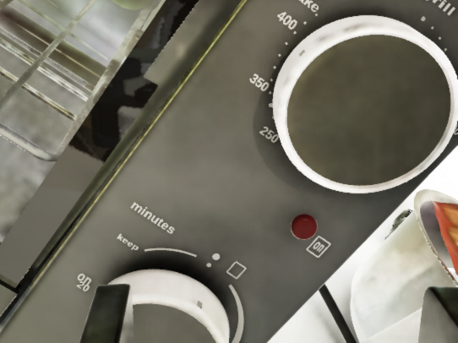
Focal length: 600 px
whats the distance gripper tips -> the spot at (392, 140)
2 inches.
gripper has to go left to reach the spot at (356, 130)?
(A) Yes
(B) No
B
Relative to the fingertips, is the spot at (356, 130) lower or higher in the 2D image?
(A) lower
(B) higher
B
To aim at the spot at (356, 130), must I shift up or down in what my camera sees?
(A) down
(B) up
B
